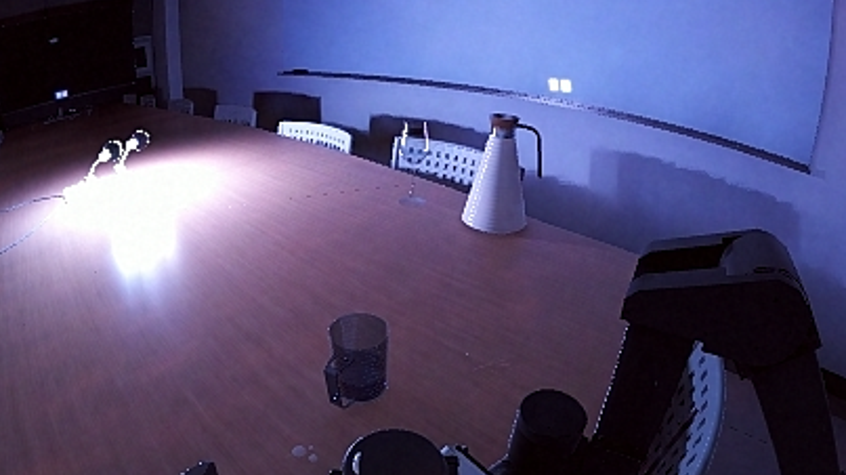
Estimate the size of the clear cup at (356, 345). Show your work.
True size: about 11.8 cm
Endpoints: (354, 403), (358, 313)
Size in pixels = sqrt((358 - 354)^2 + (403 - 313)^2) = 90 px
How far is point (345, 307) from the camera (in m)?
0.737
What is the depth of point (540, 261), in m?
0.903
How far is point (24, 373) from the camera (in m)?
0.501
